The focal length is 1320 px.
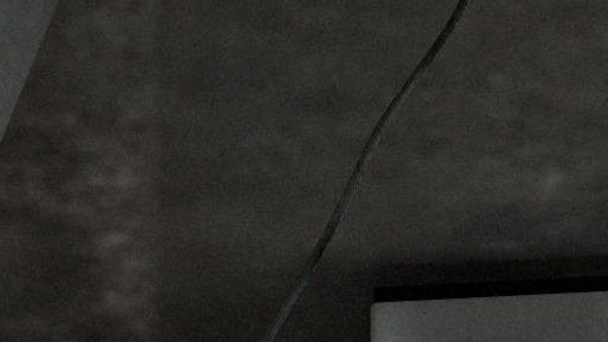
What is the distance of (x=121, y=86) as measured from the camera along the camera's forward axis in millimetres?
1738

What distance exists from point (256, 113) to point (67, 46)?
0.263 meters

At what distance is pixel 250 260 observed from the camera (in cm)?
190.9

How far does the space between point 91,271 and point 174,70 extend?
1.233 feet

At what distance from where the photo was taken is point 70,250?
1906mm

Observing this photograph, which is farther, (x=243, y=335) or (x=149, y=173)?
(x=243, y=335)

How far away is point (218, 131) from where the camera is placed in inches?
69.96

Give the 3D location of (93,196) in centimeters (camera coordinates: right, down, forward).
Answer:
(-29.5, 3.6, 184.6)

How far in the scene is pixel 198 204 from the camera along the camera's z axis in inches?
72.87

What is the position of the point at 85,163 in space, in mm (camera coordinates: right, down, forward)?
(-301, -11, 1813)

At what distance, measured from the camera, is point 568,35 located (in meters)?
1.679

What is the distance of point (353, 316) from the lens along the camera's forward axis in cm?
196.9

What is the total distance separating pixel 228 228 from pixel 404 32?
39.9 cm

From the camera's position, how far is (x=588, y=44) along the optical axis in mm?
1686

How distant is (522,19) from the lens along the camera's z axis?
1667 mm

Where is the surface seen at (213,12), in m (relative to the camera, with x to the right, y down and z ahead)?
(-0.115, -0.201, 1.670)

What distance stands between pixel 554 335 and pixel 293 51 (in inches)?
19.97

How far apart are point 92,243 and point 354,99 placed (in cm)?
44.9

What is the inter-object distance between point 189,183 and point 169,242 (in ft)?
0.366
